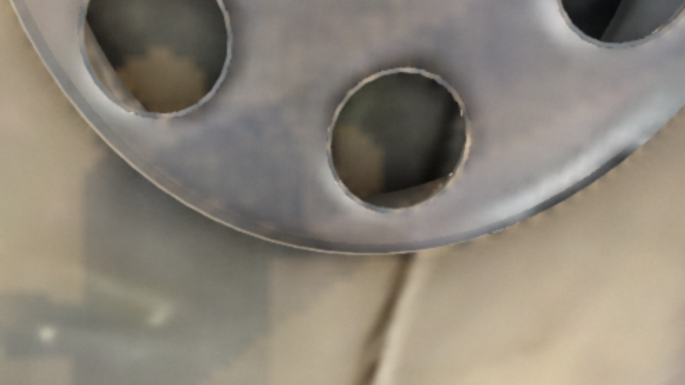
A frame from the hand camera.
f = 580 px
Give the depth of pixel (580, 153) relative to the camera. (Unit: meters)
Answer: Around 0.085 meters
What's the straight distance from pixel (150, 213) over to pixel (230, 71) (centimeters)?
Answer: Around 4.3 centimeters
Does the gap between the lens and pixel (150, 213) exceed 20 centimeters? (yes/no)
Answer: No
